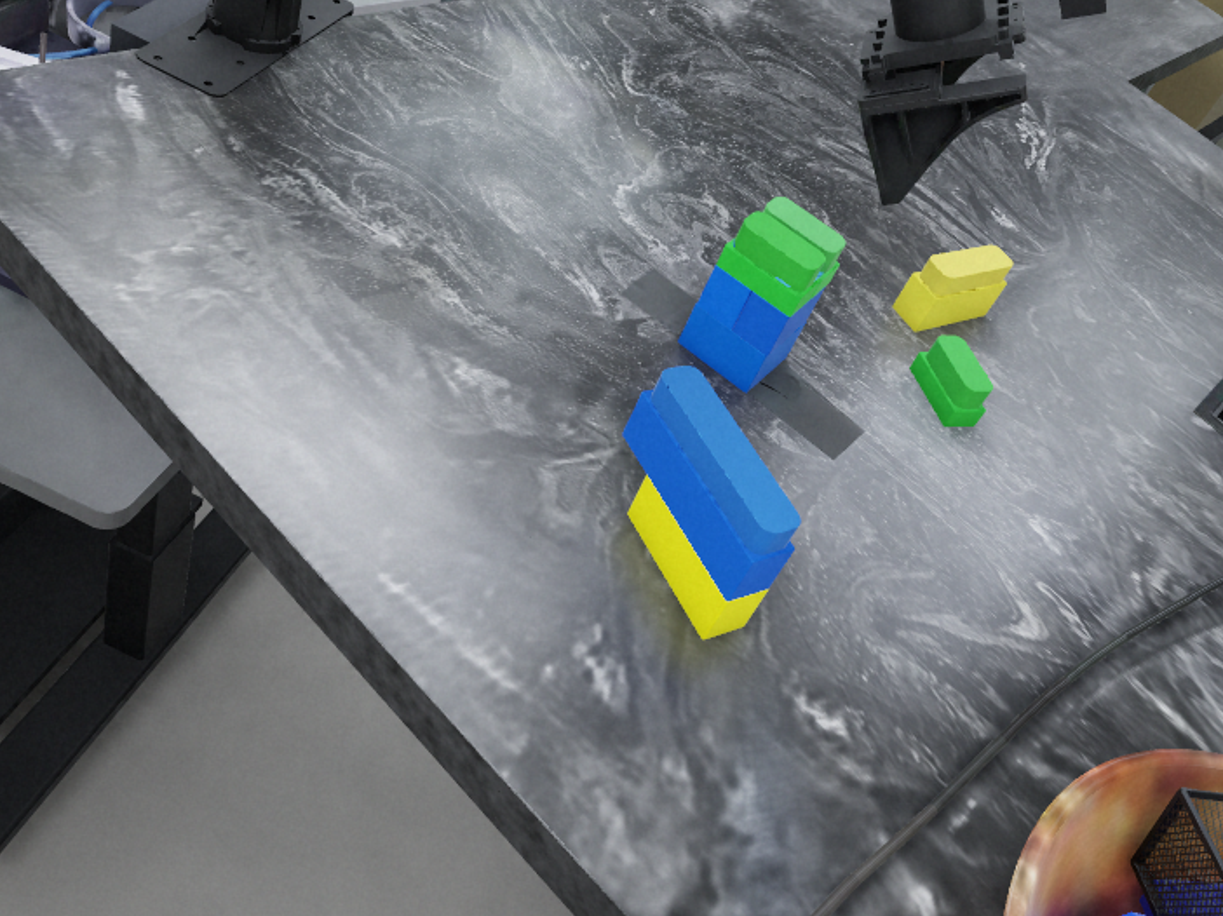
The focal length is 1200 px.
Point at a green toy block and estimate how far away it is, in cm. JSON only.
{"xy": [959, 368], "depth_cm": 91.0}
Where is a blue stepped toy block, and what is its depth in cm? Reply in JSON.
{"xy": [716, 497], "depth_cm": 66.1}
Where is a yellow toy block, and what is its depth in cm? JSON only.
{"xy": [948, 286], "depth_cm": 96.8}
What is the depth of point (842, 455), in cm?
84.9
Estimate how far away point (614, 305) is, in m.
0.869
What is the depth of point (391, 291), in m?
0.792
